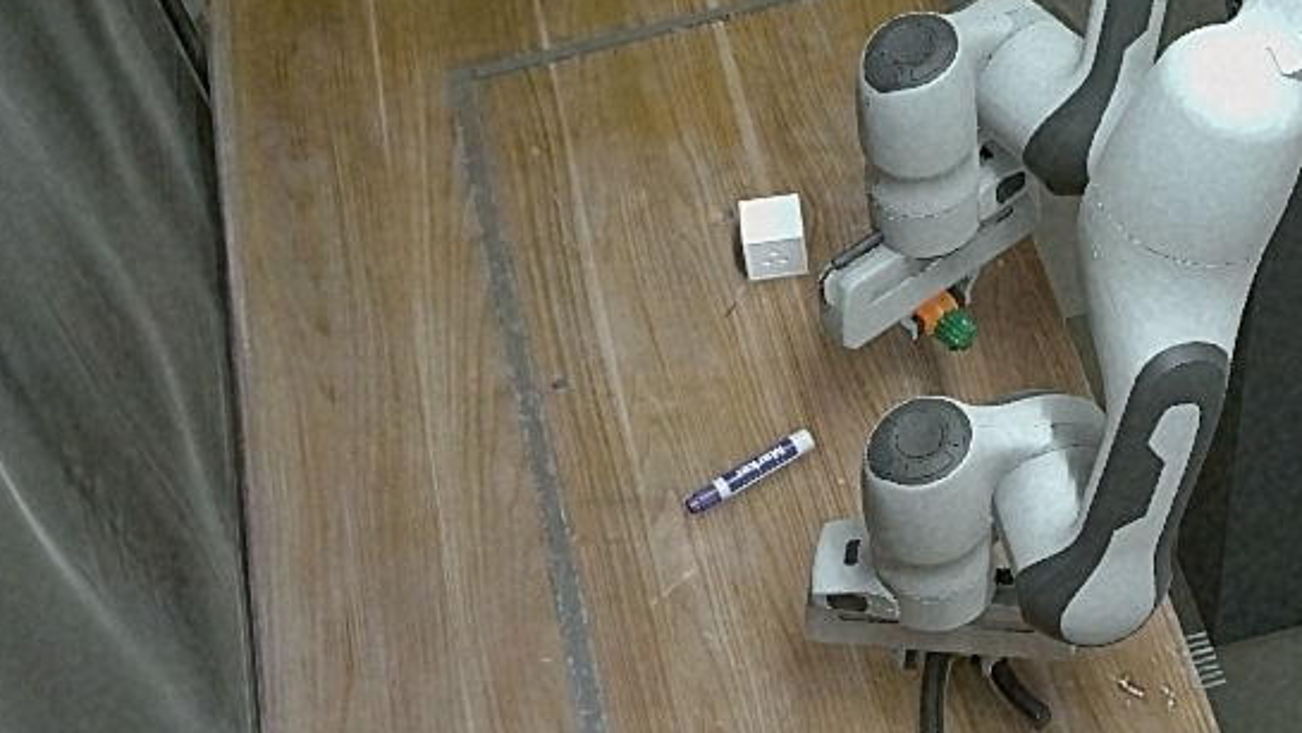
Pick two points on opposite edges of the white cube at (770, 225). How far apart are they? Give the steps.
Actual size ≈ 7.0 cm
Edge pixels: (767, 198), (778, 276)
Apparent size = sqrt((778 - 767)^2 + (276 - 198)^2) = 79 px
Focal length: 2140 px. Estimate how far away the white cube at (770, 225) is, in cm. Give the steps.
Depth = focal length * actual size / apparent size = 2140 * 7.0 / 79 = 189.6 cm
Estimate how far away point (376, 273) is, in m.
2.012
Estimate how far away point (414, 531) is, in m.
1.837
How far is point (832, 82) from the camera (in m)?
2.063
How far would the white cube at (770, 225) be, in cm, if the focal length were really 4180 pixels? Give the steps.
Depth = focal length * actual size / apparent size = 4180 * 7.0 / 79 = 370.4 cm
